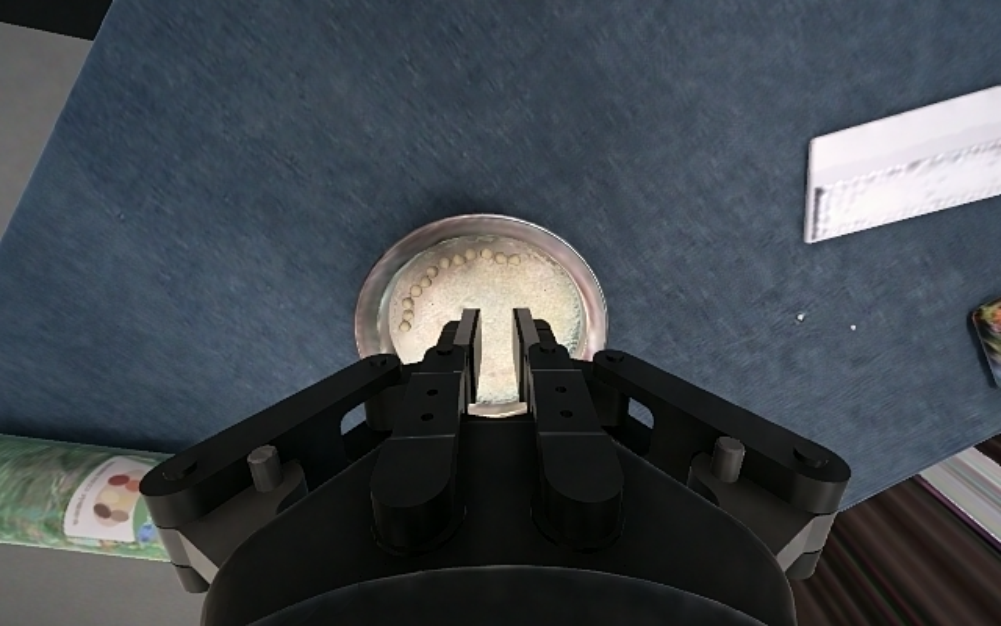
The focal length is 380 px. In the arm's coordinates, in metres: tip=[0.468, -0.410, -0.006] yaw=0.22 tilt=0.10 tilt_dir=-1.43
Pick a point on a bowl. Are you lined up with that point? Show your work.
Bowl: pixel (379, 282)
Going straight down, the gripper lands at: (497, 279)
Gap right in the picture: about -0.059 m
Gap up in the picture: about 0.005 m
Picture right, in the arm's axes = (cos(yaw), sin(yaw)) = (cos(0.22), sin(0.22)) = (0.976, 0.218)
Picture up, in the arm's axes = (-sin(yaw), cos(yaw)) = (-0.218, 0.976)
Move = gap right * picture right + gap up * picture up = -0.059 * (0.976, 0.218) + 0.005 * (-0.218, 0.976) = (-0.059, -0.008) m
New position = tip + move = (0.468, -0.410) + (-0.059, -0.008) = (0.409, -0.418) m
Distance to move = sqrt((-0.059)^2 + (-0.008)^2) = 0.060 m
Lined up (within 0.02 m)? 0.060 >= 0.02, so no
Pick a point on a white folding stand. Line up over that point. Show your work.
White folding stand: pixel (875, 193)
Going straight down, the gripper lands at: (497, 279)
Gap right in the picture: about 0.210 m
Gap up in the picture: about 0.038 m
Picture right, in the arm's axes = (cos(yaw), sin(yaw)) = (cos(0.22), sin(0.22)) = (0.976, 0.218)
Picture up, in the arm's axes = (-sin(yaw), cos(yaw)) = (-0.218, 0.976)
Move = gap right * picture right + gap up * picture up = 0.210 * (0.976, 0.218) + 0.038 * (-0.218, 0.976) = (0.197, 0.083) m
New position = tip + move = (0.468, -0.410) + (0.197, 0.083) = (0.665, -0.327) m
Distance to move = sqrt(0.197^2 + 0.083^2) = 0.214 m
Lined up before the move (within 0.02 m)? 0.214 >= 0.02, so no
